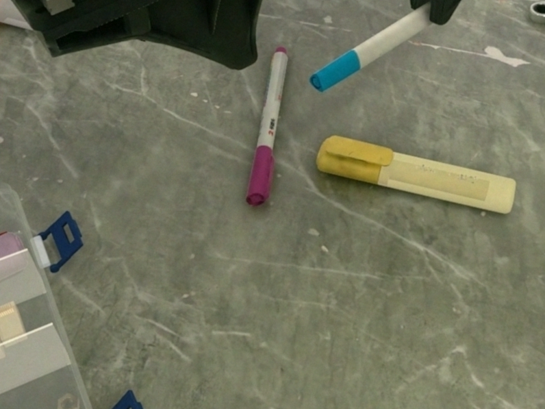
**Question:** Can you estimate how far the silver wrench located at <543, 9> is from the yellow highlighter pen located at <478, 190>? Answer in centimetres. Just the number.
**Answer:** 20.9

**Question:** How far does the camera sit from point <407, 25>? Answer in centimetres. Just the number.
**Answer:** 43.1

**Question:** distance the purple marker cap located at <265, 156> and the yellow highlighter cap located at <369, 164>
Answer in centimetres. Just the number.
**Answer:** 6.4

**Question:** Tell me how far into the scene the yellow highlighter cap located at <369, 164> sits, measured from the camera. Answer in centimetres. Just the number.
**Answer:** 42.9

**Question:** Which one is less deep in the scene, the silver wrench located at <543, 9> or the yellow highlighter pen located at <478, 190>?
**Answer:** yellow highlighter pen

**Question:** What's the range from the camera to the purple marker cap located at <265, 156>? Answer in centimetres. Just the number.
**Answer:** 43.9

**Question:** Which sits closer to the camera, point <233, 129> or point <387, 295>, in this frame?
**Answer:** point <387, 295>

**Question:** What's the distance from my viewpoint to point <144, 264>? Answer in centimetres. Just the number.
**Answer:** 40.3

